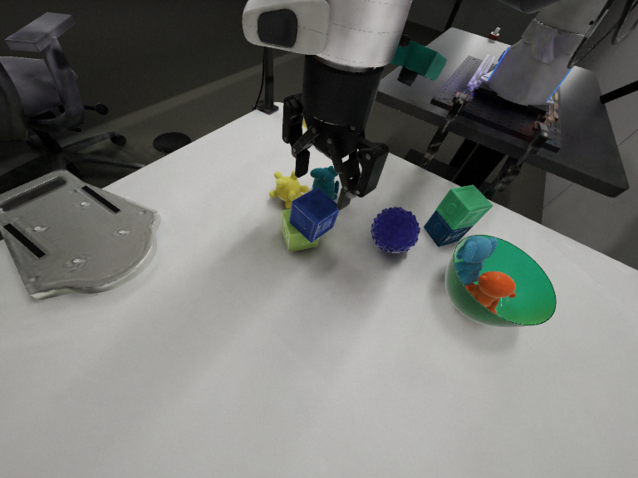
[request] what is distance between the blue cube at pixel (318, 213) and the chair at pixel (31, 101)
Options: 1232 mm | 856 mm | 2550 mm | 1772 mm
[reply] 1232 mm
[request] Is pixel (193, 112) located more distant from the camera compared to the chair at pixel (31, 101)?
Options: No | Yes
[reply] Yes
[request] Find the distance between the green cube at pixel (461, 202) and the camera.
Options: 437 mm | 301 mm
[reply] 437 mm
[request] Find the depth of the light blue toy at pixel (479, 249).
Options: 395 mm | 640 mm | 1035 mm
[reply] 395 mm
[request] Please report the distance between the lens and the purple ball at pixel (390, 232).
Options: 738 mm | 248 mm | 428 mm
[reply] 428 mm
[request] The blue cube at pixel (318, 213): more than 700 mm from the lens or not?
Options: No | Yes
[reply] No
[request] what depth is the yellow toy at pixel (294, 190) at
Options: 492 mm | 777 mm
[reply] 492 mm
[request] Tell me which of pixel (486, 80) and the grey metal plate at pixel (51, 226) is more distant from the lens.
Options: pixel (486, 80) | the grey metal plate at pixel (51, 226)
[reply] pixel (486, 80)
